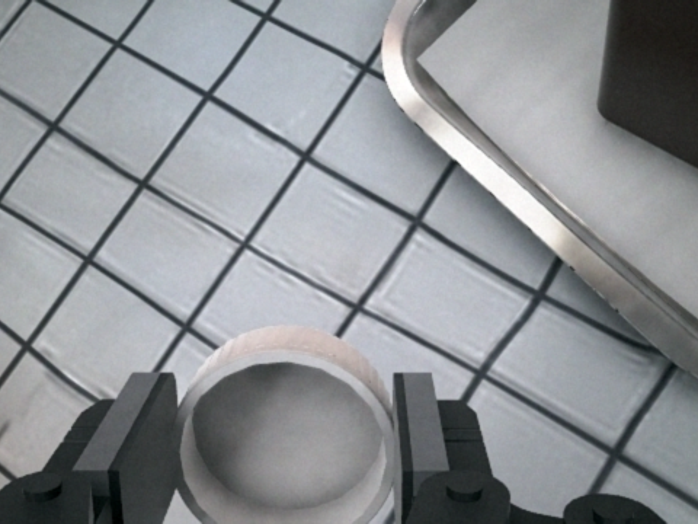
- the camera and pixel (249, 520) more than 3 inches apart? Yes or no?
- Yes
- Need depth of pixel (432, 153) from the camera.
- 0.318 meters
